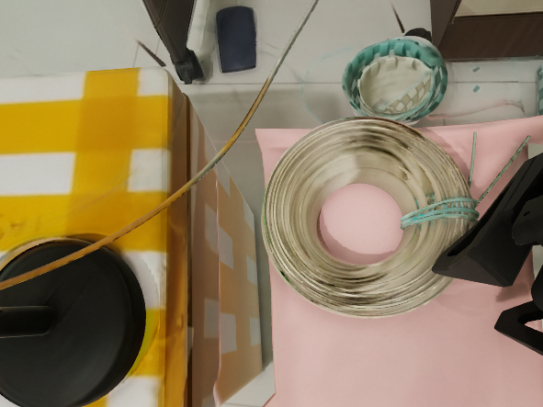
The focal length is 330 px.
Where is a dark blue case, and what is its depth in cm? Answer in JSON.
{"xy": [239, 55], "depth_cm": 69.5}
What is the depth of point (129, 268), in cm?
22.8
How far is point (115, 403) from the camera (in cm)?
21.5
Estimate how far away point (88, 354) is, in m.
0.203
